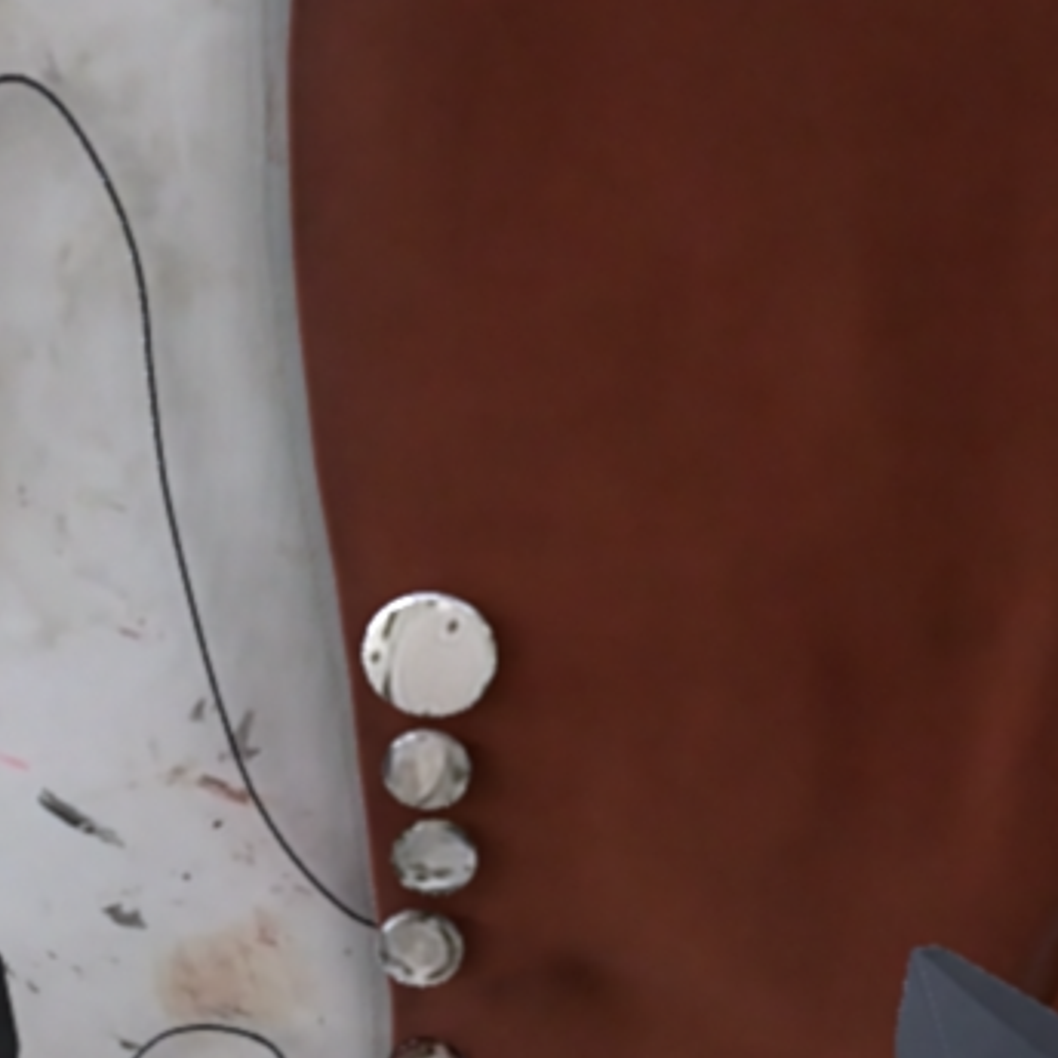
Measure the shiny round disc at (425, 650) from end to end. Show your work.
Physical span ≈ 1.9 cm
Edges: (384, 609), (476, 700)
Span in the image = √((476 − 384)² + (700 − 609)²) = 129 px
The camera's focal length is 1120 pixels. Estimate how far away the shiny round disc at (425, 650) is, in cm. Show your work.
Depth = focal length × physical span ÷ span in the image = 1120 × 1.9 ÷ 129 = 16.5 cm
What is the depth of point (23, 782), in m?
0.183
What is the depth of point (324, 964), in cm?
19.7
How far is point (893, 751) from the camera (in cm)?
17.0
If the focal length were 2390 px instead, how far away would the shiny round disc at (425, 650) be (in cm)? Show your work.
Depth = focal length × physical span ÷ span in the image = 2390 × 1.9 ÷ 129 = 35.2 cm
